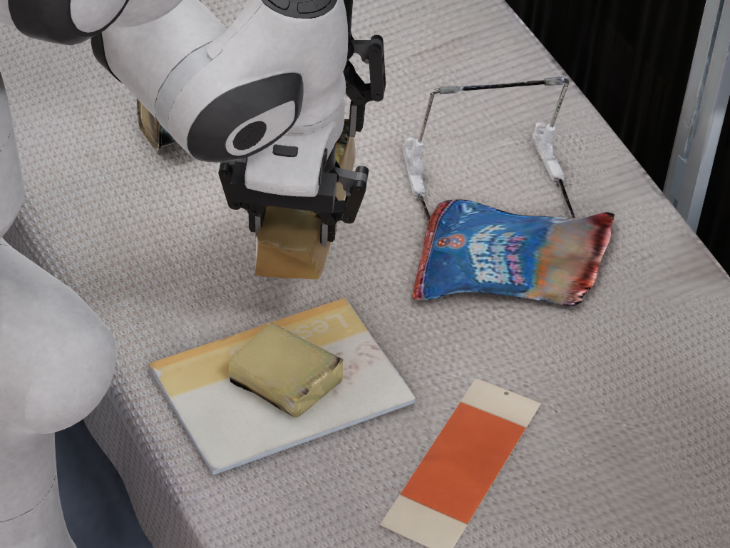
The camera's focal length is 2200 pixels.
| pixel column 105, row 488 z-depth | 2.4 m |
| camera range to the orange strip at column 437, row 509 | 2.0 m |
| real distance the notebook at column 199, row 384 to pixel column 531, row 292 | 0.3 m |
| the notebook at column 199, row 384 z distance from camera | 2.1 m |
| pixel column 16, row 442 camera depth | 1.7 m |
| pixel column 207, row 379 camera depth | 2.1 m |
